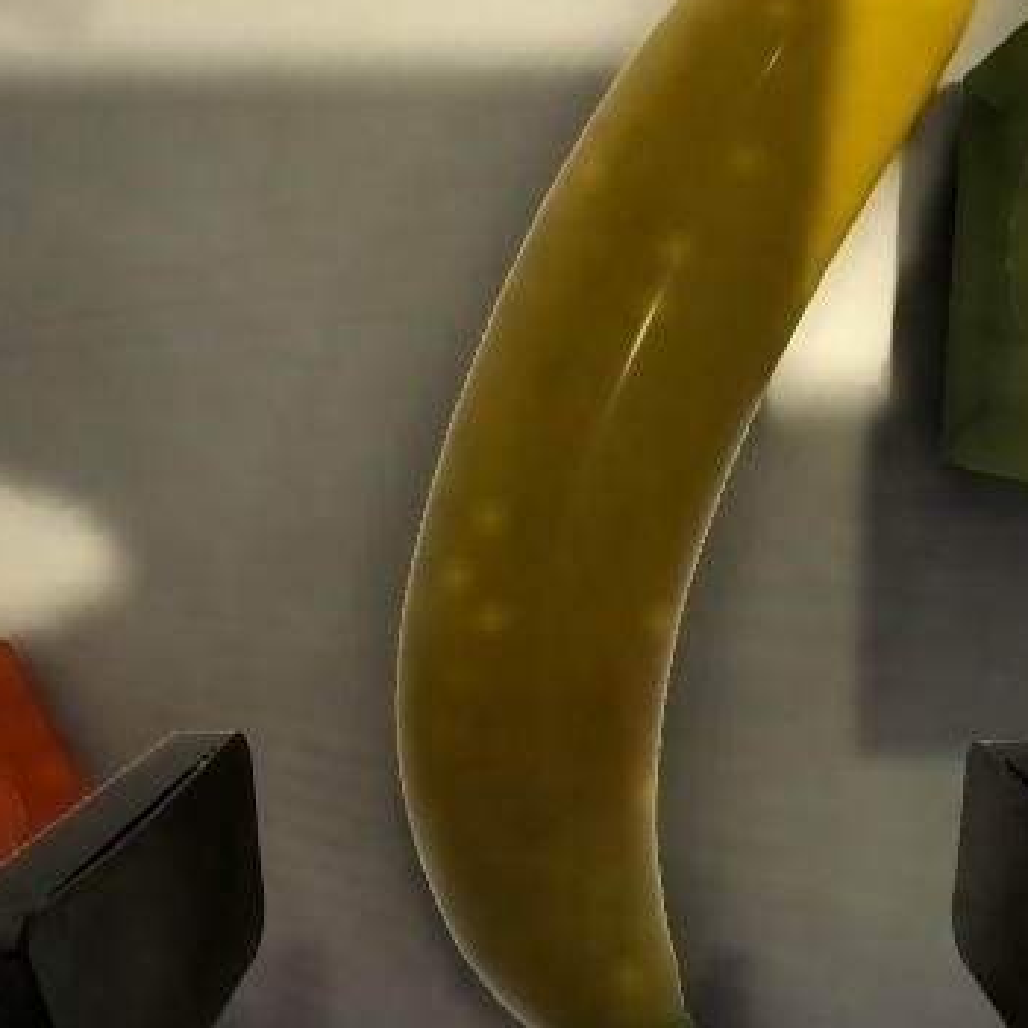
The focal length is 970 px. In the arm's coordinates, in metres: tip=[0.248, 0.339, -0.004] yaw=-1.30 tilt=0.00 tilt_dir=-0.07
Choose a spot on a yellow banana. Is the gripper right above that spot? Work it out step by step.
Yellow banana: pixel (632, 453)
Going straight down, the gripper lands at: (605, 720)
Offset right in the image ~ 0.003 m
Offset up in the image ~ 0.033 m
Image right, in the arm's axes = (cos(yaw), sin(yaw)) = (cos(-1.30), sin(-1.30)) = (0.267, -0.964)
Image up, in the arm's axes = (-sin(yaw), cos(yaw)) = (0.964, 0.267)
Move = offset right * image right + offset up * image up = 0.003 * (0.267, -0.964) + 0.033 * (0.964, 0.267) = (0.033, 0.006) m
New position = tip + move = (0.248, 0.339) + (0.033, 0.006) = (0.281, 0.345) m
Distance to move = sqrt(0.033**2 + 0.006**2) = 0.034 m
Lined up (within 0.02 m)? 0.034 >= 0.02, so no
